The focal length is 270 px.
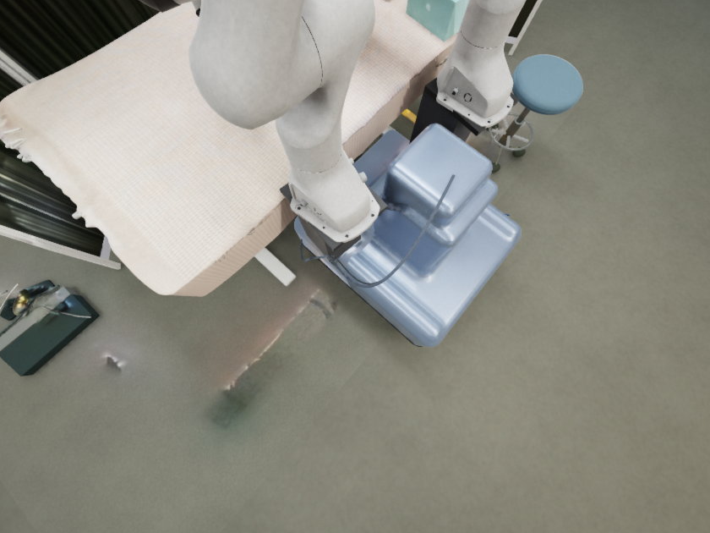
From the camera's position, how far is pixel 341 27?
1.020 ft

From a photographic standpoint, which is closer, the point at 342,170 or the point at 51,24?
the point at 342,170

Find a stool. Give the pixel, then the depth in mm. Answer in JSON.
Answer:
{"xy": [549, 89], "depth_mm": 1063}

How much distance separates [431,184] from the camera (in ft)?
2.07

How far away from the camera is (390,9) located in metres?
0.82

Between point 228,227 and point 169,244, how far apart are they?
135mm

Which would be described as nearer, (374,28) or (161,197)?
(161,197)

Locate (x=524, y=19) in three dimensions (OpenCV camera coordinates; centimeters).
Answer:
(102.0, -148.9, 153.1)

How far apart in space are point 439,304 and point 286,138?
73.7cm

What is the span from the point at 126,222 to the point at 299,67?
59.3cm

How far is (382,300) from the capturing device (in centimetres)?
95.2

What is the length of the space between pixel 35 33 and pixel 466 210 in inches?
61.45

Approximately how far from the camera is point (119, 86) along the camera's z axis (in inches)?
29.29

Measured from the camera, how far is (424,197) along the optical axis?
2.087 ft

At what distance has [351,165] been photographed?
0.57 meters

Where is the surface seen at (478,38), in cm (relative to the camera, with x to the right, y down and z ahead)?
(27.6, -51.0, 57.1)

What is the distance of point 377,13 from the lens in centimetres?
81.3

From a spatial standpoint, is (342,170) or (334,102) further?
(342,170)
